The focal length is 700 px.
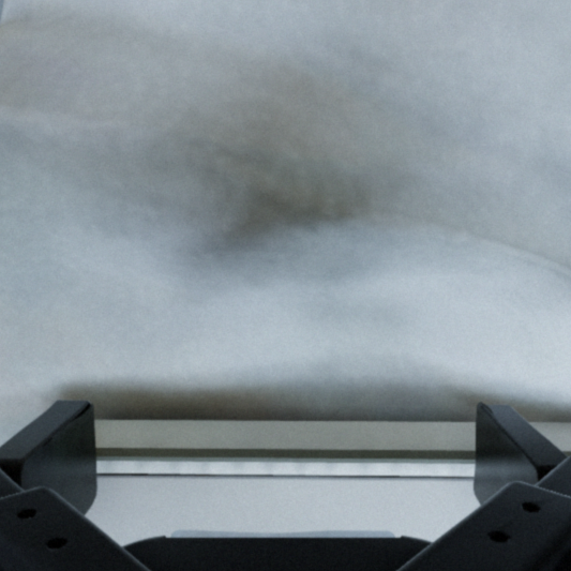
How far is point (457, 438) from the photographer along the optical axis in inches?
7.41

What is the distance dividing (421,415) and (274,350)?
0.046m

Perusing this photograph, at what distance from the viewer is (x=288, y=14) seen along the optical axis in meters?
0.191

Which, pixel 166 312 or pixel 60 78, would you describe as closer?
pixel 60 78

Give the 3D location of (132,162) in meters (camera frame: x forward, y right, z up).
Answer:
(0.180, -0.039, 0.032)

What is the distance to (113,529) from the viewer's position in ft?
0.608

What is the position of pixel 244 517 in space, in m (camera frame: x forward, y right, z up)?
(0.184, -0.011, -0.061)

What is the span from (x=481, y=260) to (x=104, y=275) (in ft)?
0.339

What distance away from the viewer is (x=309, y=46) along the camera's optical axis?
0.634ft

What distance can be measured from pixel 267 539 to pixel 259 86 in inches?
5.18

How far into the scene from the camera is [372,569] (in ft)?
0.265

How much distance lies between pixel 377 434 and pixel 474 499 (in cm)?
3.0

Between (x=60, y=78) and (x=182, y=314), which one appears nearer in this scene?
(x=60, y=78)

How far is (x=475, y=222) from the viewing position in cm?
18.5

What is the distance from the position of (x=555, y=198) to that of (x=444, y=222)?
3.5 centimetres

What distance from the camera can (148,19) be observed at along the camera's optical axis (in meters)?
0.187

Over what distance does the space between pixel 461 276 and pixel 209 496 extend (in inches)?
3.57

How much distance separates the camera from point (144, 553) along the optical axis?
0.084 meters

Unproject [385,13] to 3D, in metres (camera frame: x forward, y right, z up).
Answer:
(0.192, 0.027, 0.075)

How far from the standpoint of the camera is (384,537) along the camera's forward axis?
0.295ft
